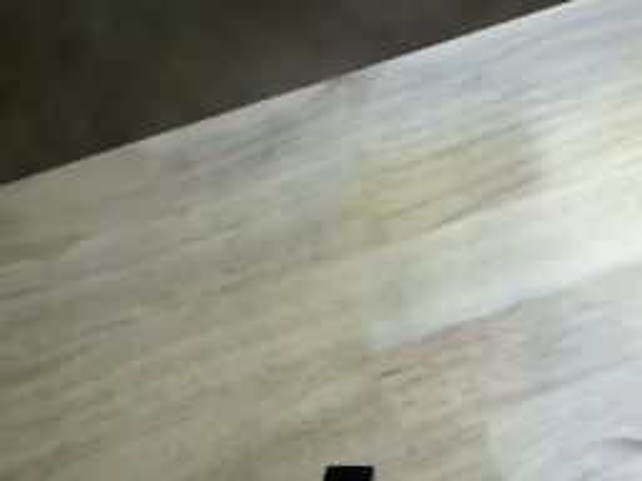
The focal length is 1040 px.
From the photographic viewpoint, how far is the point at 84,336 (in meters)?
0.533

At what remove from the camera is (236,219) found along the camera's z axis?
52.9 cm

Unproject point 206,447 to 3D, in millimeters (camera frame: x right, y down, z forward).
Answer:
(-57, 105, 537)

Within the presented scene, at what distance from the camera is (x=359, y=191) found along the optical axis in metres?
0.528

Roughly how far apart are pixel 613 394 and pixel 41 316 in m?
0.293

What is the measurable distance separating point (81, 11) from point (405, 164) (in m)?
0.755

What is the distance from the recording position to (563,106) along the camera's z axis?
0.526 meters

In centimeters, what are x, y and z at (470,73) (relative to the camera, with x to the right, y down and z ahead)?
(7.6, -8.4, 52.4)

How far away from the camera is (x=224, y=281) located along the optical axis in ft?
1.742

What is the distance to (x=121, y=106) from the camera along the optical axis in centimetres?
119.8

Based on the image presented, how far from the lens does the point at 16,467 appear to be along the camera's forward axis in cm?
53.7

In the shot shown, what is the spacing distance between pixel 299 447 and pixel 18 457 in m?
0.137

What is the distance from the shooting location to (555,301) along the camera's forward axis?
1.748 ft

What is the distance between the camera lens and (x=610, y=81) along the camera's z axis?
1.722 ft

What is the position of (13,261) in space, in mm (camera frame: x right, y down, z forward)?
(-146, 11, 530)
